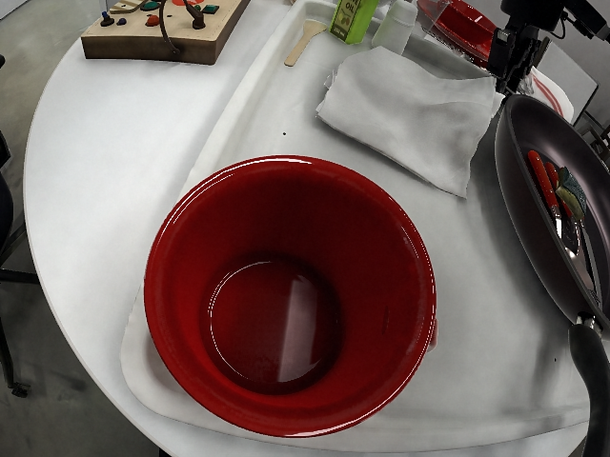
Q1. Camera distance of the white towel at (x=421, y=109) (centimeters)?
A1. about 24.2 centimeters

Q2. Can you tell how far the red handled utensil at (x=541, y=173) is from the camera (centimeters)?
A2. about 28.0 centimeters

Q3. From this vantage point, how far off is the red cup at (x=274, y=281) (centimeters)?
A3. about 16.3 centimeters

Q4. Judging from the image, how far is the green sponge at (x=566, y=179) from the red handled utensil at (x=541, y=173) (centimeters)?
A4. about 3.3 centimeters

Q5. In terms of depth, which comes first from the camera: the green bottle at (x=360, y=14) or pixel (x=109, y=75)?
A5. pixel (x=109, y=75)

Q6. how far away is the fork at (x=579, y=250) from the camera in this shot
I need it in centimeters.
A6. about 24.4 centimeters

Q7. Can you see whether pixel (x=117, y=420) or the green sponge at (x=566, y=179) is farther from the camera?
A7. pixel (x=117, y=420)

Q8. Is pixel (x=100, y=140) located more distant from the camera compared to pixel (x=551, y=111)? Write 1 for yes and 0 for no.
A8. 0

